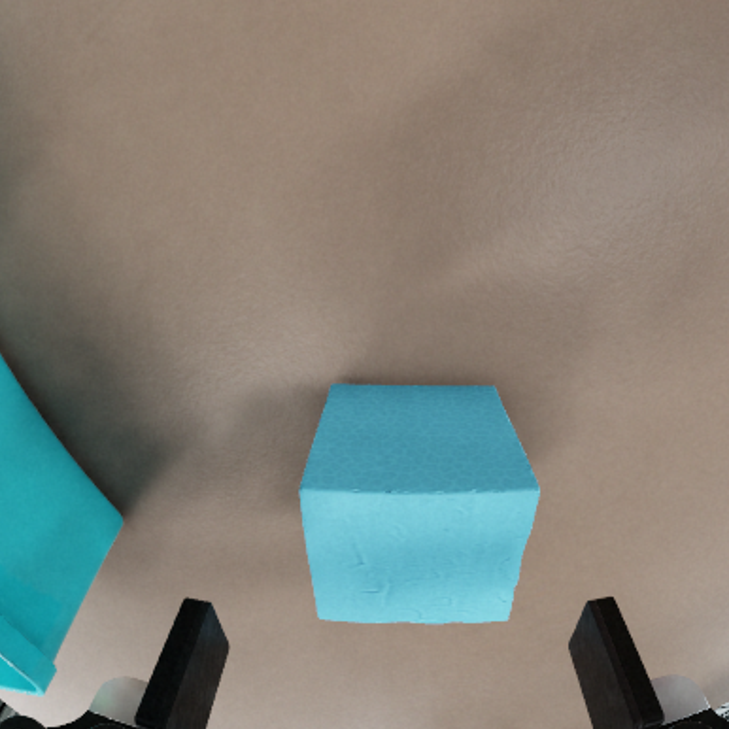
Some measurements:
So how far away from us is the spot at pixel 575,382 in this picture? 0.164 m
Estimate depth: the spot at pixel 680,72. 0.114 m
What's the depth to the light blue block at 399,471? 0.124 m
